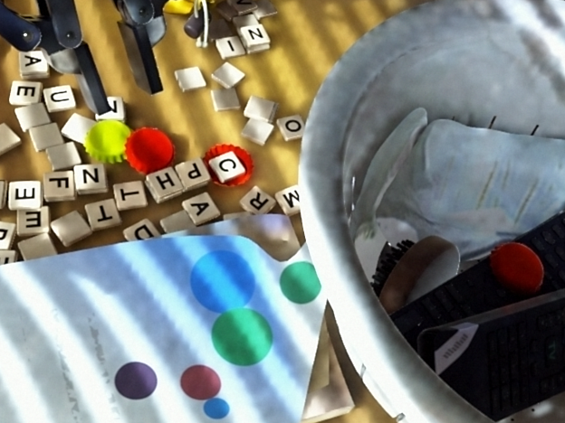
[INFO] the paperback book seen at (126, 380) distance from lens: 34.2 cm.
[INFO] relative depth point (492, 83) wrt point (383, 367): 14.5 cm.
[INFO] deeper of point (185, 21) and point (411, 330): Point (185, 21).
[INFO] estimated depth of point (356, 352): 30.3 cm.
[INFO] point (226, 17) camera range: 52.9 cm.
